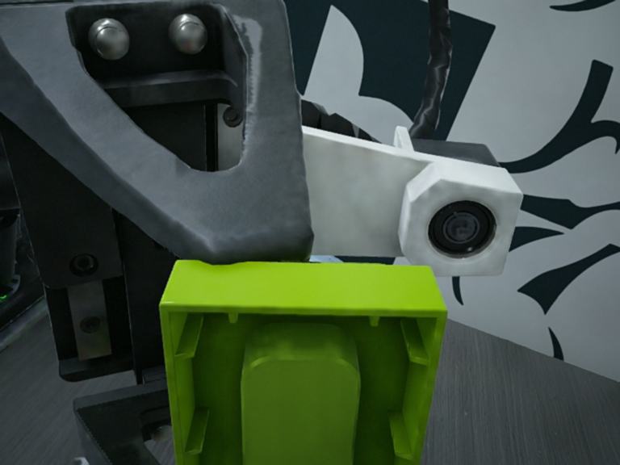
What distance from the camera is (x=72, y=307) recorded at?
0.163m

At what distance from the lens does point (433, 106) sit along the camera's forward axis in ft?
0.781

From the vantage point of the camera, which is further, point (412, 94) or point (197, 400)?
point (412, 94)

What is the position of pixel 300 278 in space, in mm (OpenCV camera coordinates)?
(-1, 5, 67)

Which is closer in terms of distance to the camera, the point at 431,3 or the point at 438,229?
the point at 438,229

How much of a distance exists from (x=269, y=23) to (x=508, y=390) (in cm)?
50.1

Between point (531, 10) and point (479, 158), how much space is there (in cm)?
44.2

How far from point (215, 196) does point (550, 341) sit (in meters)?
0.691

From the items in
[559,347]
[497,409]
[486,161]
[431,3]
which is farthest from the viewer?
[559,347]

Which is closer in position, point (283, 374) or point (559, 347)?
point (283, 374)

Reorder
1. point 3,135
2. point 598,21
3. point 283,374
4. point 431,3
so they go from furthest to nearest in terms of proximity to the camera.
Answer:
1. point 598,21
2. point 431,3
3. point 3,135
4. point 283,374

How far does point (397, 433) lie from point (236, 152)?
103 millimetres

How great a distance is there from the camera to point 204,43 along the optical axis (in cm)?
11.7

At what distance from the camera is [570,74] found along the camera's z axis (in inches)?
22.22

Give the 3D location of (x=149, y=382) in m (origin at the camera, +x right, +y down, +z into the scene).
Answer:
(-0.046, 0.043, 0.164)

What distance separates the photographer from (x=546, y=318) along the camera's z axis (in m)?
0.673

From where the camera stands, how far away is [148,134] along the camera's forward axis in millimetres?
139

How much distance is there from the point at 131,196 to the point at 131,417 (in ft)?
0.310

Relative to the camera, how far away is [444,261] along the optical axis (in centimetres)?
17.3

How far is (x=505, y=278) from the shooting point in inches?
26.18

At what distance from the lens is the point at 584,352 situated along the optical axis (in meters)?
0.679

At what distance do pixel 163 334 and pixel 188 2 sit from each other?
0.079m

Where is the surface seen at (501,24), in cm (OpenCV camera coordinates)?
(18.9, -20.5, 56.0)
